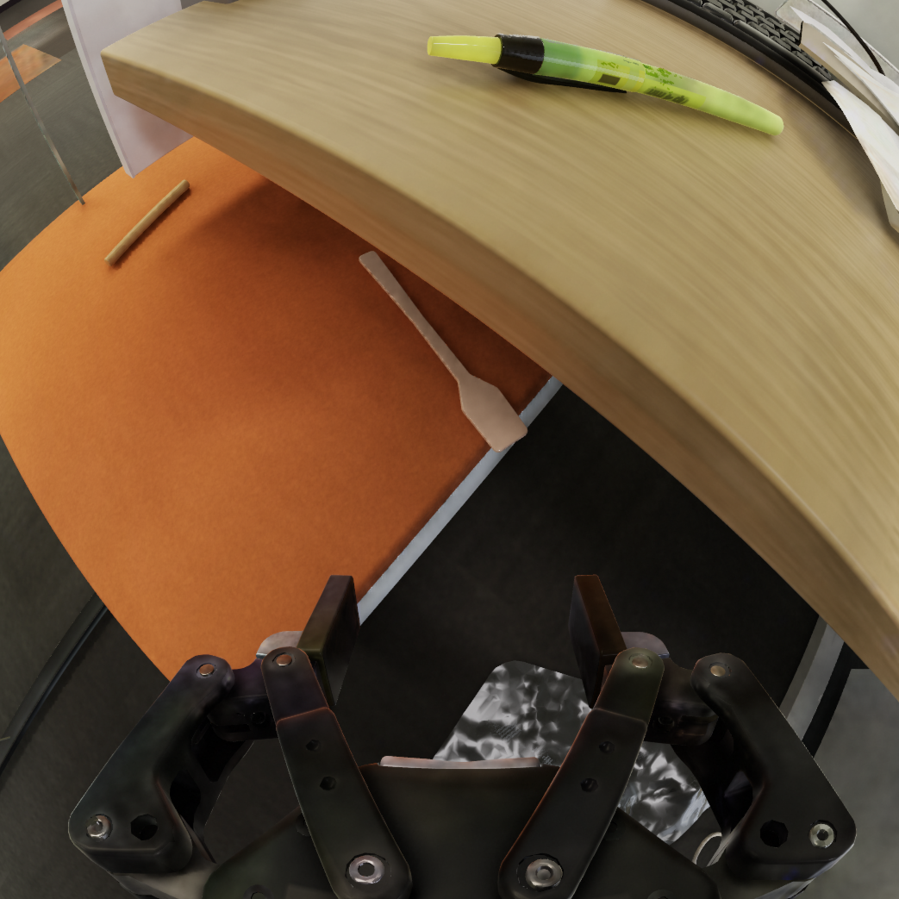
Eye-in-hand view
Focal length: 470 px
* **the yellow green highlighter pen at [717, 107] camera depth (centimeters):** 13.0
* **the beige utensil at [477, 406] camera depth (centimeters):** 24.7
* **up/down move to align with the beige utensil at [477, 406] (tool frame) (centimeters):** up by 3.7
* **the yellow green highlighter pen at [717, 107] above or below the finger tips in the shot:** above
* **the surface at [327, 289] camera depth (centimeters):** 25.7
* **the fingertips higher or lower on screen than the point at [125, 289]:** lower
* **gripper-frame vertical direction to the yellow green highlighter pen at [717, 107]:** up
